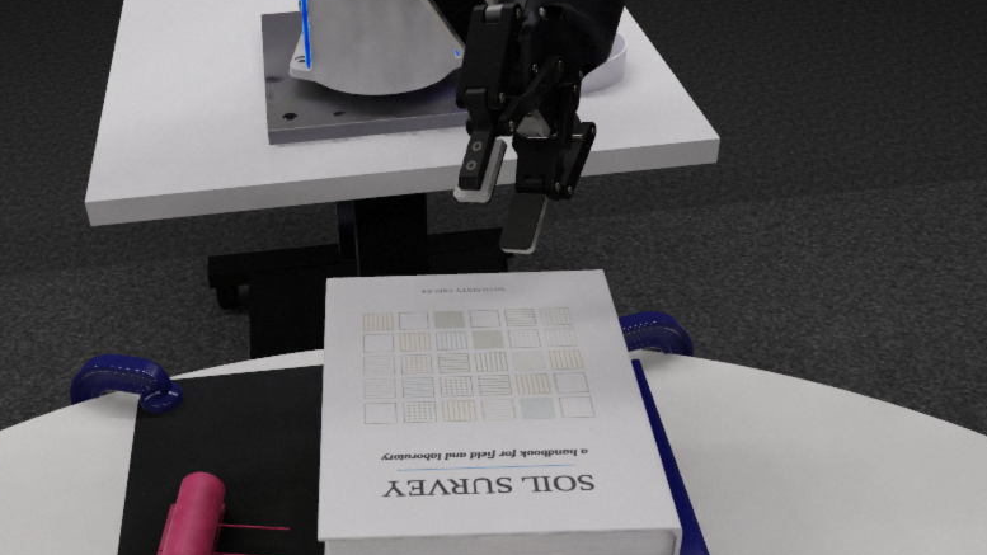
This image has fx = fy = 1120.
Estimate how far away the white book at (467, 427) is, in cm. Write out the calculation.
Physical size ~ 18.0 cm
Opposite edges: (321, 433), (648, 420)
Apparent size = sqrt((648 - 321)**2 + (433 - 420)**2) = 327 px
Depth = focal length * physical size / apparent size = 1120 * 18.0 / 327 = 61.7 cm
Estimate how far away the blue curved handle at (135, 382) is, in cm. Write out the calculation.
Physical size ~ 8.1 cm
Opposite edges: (73, 377), (181, 387)
Apparent size = sqrt((181 - 73)**2 + (387 - 377)**2) = 108 px
Depth = focal length * physical size / apparent size = 1120 * 8.1 / 108 = 84.0 cm
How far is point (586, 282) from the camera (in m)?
0.722
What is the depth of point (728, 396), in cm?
81.1
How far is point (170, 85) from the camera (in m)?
1.212
